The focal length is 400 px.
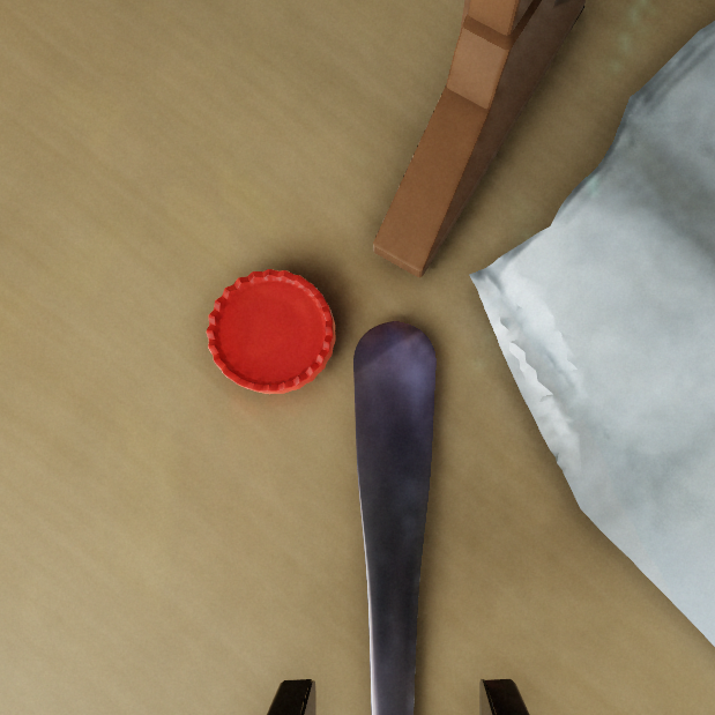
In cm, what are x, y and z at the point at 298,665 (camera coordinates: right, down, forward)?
(-1.3, 7.8, 9.4)

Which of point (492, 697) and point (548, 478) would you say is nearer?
point (492, 697)

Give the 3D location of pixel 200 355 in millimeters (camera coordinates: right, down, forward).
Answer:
(-41, 1, 114)

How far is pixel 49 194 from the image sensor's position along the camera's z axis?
0.13m

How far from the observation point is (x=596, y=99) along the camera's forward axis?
118mm

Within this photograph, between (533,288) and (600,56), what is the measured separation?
0.277ft

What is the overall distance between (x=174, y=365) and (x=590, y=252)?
10.9cm

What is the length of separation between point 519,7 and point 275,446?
0.353 ft

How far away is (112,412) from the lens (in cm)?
11.3

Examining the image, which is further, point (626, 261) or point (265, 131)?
point (265, 131)

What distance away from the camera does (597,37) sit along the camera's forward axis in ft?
0.40

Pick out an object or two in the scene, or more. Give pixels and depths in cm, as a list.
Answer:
- red disc (297, 336): 10.7 cm

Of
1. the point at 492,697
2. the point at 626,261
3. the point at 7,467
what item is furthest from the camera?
the point at 7,467

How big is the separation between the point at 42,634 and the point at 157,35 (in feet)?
0.56

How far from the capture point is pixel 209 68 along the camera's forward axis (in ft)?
0.43

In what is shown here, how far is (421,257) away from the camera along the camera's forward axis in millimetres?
106

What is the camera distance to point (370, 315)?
0.364 ft

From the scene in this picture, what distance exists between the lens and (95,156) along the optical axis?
13.0cm
